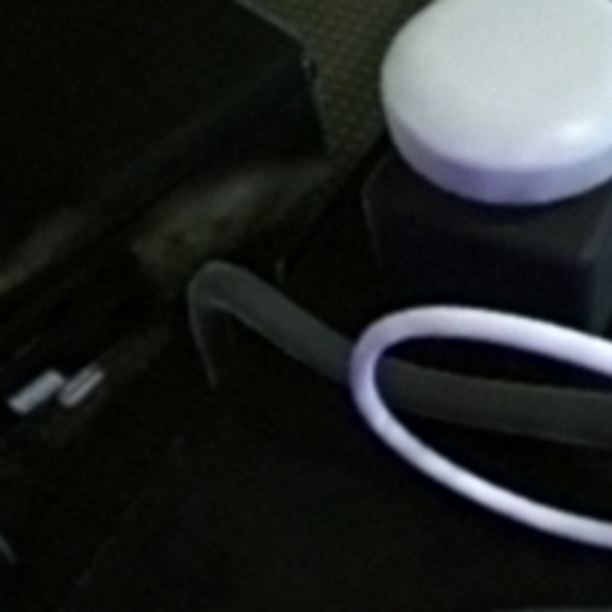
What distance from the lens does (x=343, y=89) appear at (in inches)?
57.95

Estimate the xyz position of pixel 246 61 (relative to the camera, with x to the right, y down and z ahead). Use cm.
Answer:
(-6.8, -29.2, 118.6)

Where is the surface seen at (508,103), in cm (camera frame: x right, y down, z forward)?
(4.9, -4.9, 23.3)

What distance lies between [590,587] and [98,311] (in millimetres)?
1005

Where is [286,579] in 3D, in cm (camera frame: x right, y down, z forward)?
(-0.5, 7.4, 26.9)

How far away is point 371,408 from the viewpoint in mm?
240

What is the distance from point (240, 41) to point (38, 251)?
0.352m

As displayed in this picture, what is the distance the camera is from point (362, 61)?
150.0cm

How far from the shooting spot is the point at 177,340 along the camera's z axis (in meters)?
1.268

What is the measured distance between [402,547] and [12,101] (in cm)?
106.5

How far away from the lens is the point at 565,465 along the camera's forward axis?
0.270 m

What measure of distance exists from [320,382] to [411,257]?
4.9 centimetres

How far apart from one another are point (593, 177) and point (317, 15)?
1413mm

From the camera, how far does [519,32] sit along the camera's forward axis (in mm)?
244

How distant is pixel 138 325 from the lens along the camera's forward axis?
126.8cm

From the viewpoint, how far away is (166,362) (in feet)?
4.105

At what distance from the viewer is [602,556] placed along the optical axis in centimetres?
25.3
